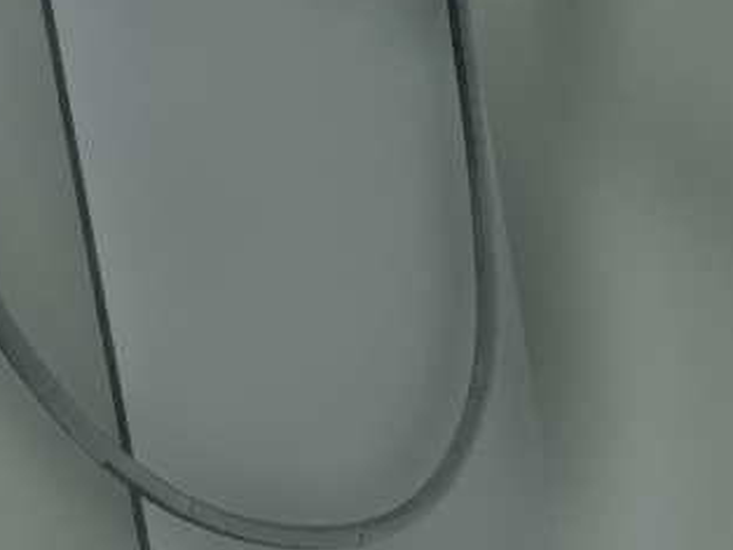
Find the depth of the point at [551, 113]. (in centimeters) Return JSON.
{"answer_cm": 69.5}
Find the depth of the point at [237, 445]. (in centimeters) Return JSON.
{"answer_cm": 61.1}
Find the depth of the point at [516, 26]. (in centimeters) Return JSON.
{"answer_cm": 68.8}
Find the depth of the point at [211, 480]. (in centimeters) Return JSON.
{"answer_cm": 60.5}
